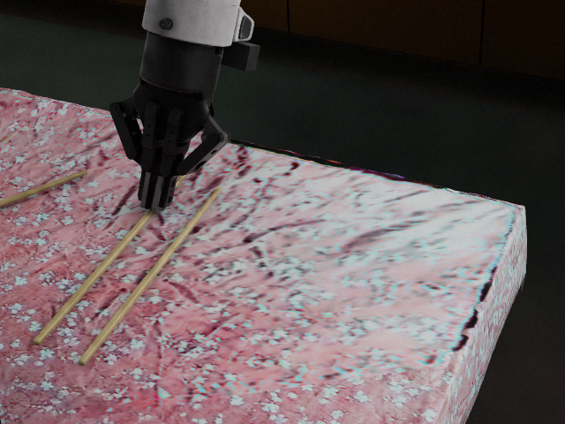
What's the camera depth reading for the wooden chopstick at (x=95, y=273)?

1.26 meters

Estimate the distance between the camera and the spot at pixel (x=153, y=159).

1.31 meters

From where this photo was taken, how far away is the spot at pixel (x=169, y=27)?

1.25 meters

